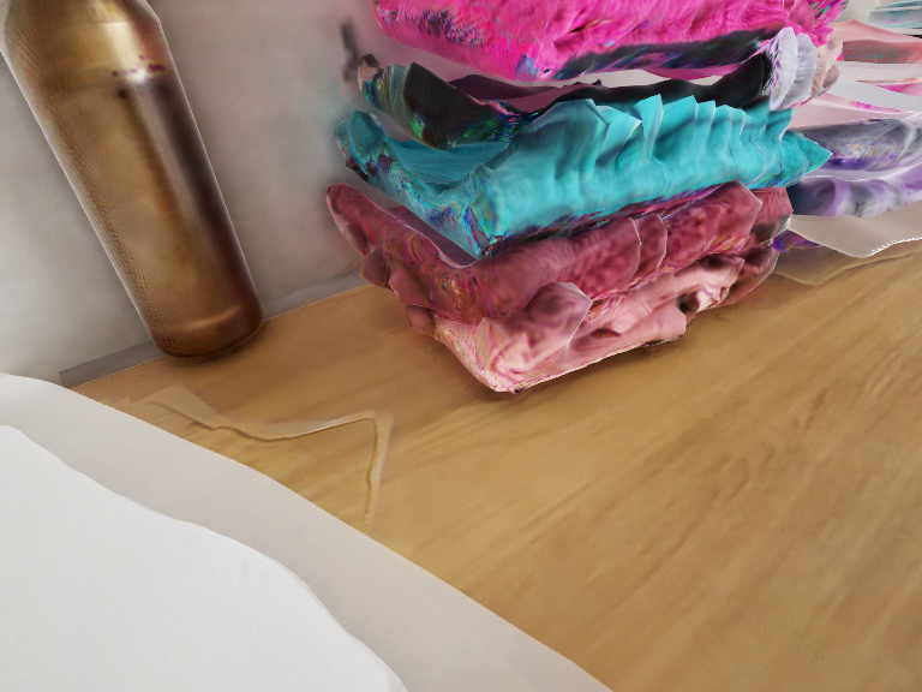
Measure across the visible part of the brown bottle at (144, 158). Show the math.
Actual size ≈ 5.8 cm
Edges: (75, 195), (199, 130)
Size in pixels = √((199 − 75)² + (195 − 130)²) = 140 px
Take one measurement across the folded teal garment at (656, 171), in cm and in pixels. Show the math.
Actual size ≈ 22.8 cm
Edges: (373, 186), (823, 163)
Size in pixels = √((823 − 373)² + (186 − 163)²) = 451 px
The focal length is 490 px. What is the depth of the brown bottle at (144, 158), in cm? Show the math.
Depth = focal length × actual size / size in pixels = 490 × 5.8 / 140 = 20.3 cm
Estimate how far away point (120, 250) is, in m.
0.219
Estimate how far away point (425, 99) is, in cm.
19.1
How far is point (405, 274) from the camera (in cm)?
23.5
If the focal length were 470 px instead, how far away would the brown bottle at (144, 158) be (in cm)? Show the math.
Depth = focal length × actual size / size in pixels = 470 × 5.8 / 140 = 19.5 cm
